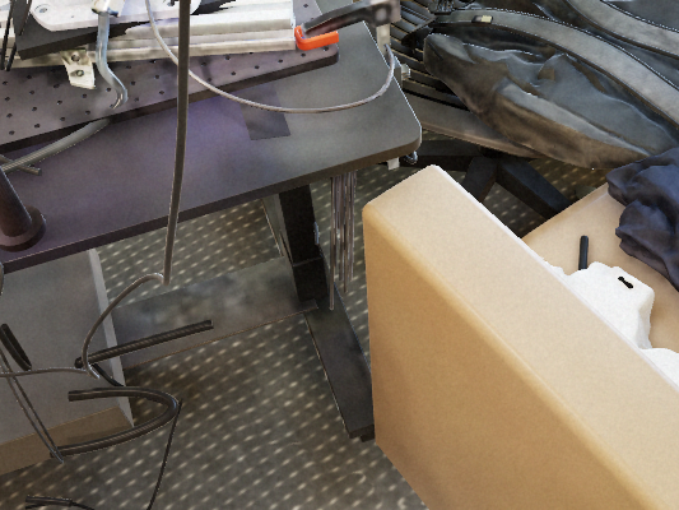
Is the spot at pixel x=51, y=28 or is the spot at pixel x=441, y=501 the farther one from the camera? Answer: the spot at pixel x=441, y=501
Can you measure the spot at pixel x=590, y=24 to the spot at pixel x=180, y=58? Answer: around 104.0 cm
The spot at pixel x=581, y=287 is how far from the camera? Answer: around 102.6 cm
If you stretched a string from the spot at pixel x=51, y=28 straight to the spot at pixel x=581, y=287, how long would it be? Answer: around 65.4 cm
